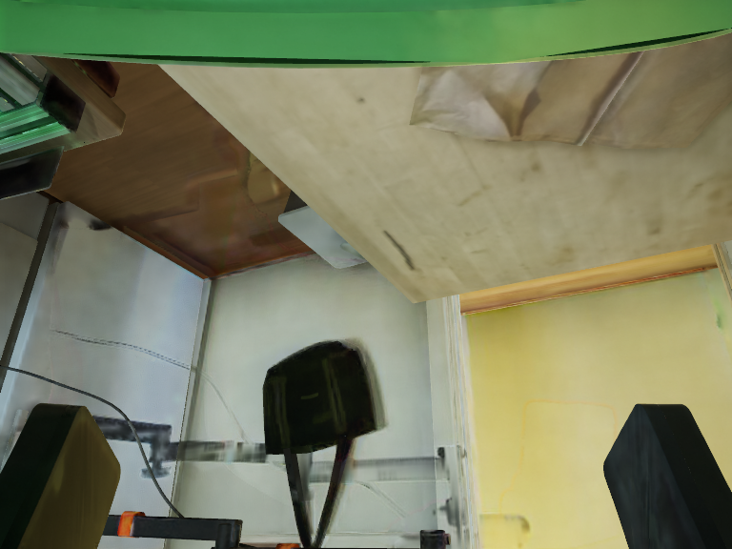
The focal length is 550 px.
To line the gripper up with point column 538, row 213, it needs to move 6 inches right.
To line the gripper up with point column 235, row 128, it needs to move 3 inches left.
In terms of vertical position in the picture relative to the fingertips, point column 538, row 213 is further up.
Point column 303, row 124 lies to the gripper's left.
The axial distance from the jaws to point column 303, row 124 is 11 inches.
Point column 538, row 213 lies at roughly 18 inches from the camera.
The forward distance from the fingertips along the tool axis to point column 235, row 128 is 11 inches.
